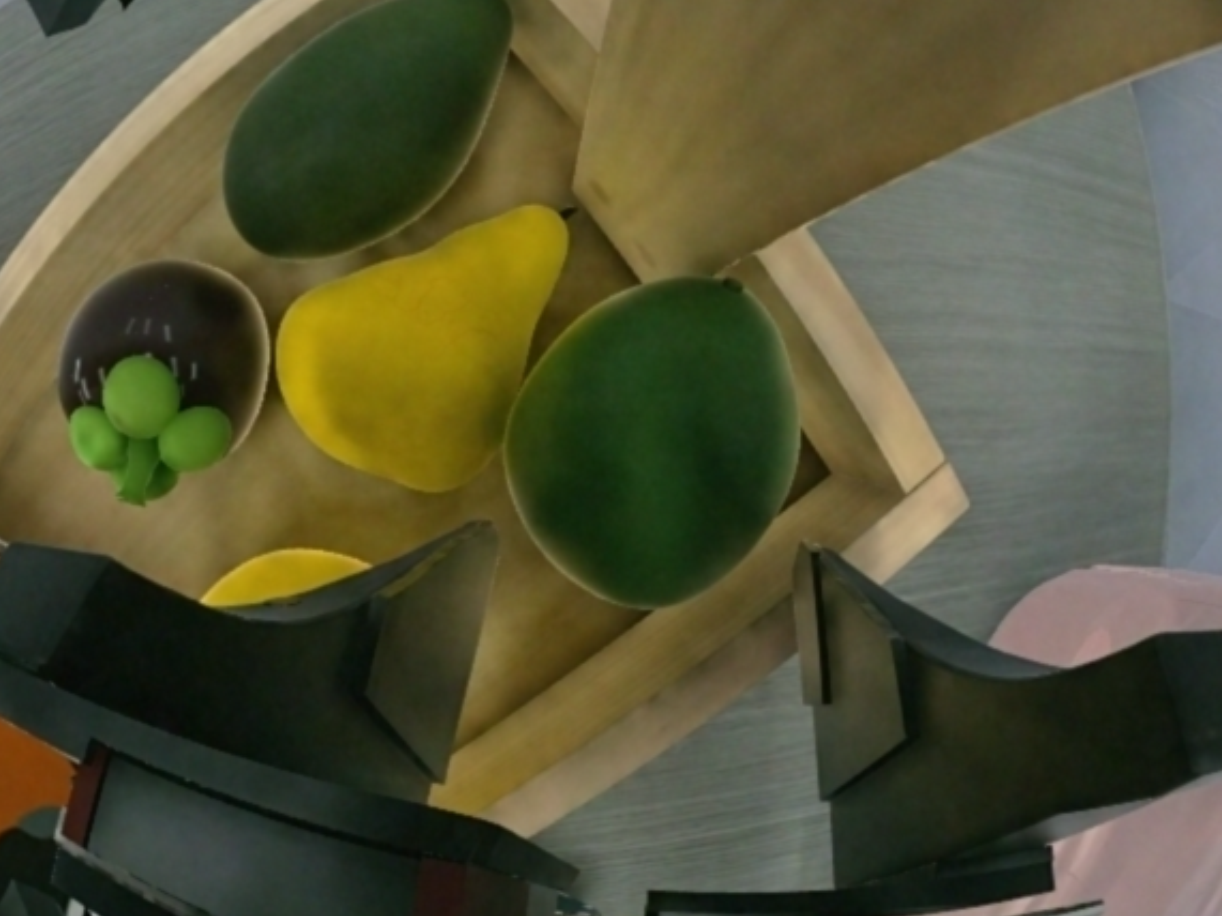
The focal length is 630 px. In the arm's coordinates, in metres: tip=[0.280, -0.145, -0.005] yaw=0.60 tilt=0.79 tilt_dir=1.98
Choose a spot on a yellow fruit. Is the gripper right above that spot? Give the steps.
Yellow fruit: pixel (433, 382)
Spot straight below the gripper: (623, 494)
Offset right in the picture ~ -0.049 m
Offset up in the picture ~ 0.031 m
Picture right, in the arm's axes = (cos(yaw), sin(yaw)) = (cos(0.60), sin(0.60)) = (0.825, 0.565)
Picture up, in the arm's axes = (-sin(yaw), cos(yaw)) = (-0.565, 0.825)
Move = offset right * picture right + offset up * picture up = -0.049 * (0.825, 0.565) + 0.031 * (-0.565, 0.825) = (-0.058, -0.002) m
Goal = tip + move = (0.280, -0.145) + (-0.058, -0.002) = (0.222, -0.147) m
Distance to move = sqrt((-0.058)**2 + (-0.002)**2) = 0.058 m
Lined up (within 0.02 m)? 0.058 >= 0.02, so no
